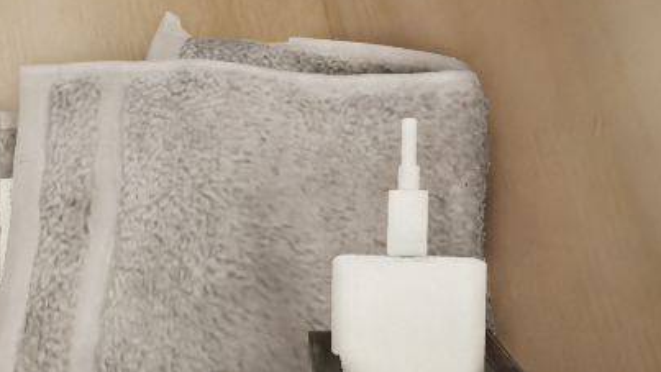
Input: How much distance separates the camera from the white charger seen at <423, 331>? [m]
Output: 0.146 m
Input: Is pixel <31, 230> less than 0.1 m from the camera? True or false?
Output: False
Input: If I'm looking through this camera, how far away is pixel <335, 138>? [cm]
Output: 22.0 cm
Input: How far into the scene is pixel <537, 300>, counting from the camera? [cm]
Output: 22.7 cm
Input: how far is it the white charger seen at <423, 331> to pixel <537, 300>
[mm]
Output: 96 mm
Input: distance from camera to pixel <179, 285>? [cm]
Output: 19.1 cm
